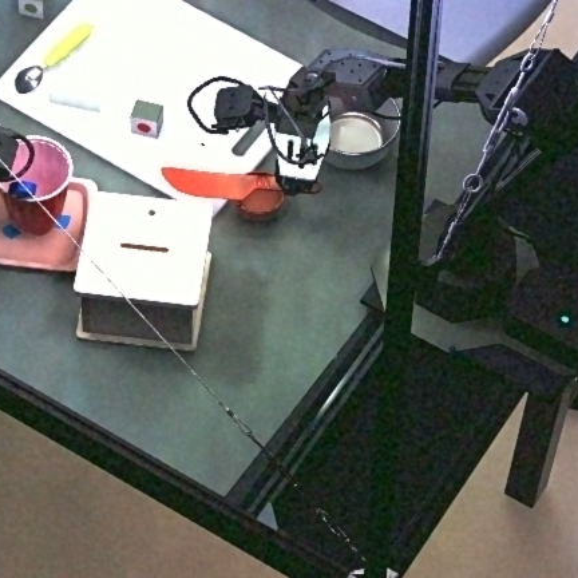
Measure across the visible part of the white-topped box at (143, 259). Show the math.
Real span ≈ 18.5 cm
Edge pixels: (133, 347), (151, 198)
Apparent span = sqrt((151 - 133)^2 + (347 - 198)^2) = 150 px
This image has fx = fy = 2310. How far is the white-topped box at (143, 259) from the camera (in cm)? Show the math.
Depth = focal length * real span / apparent span = 2310 * 18.5 / 150 = 284.9 cm
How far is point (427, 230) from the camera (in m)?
2.814
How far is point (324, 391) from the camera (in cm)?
281.1
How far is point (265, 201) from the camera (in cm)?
296.0
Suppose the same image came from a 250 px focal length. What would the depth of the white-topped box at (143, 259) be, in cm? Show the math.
Depth = focal length * real span / apparent span = 250 * 18.5 / 150 = 30.8 cm
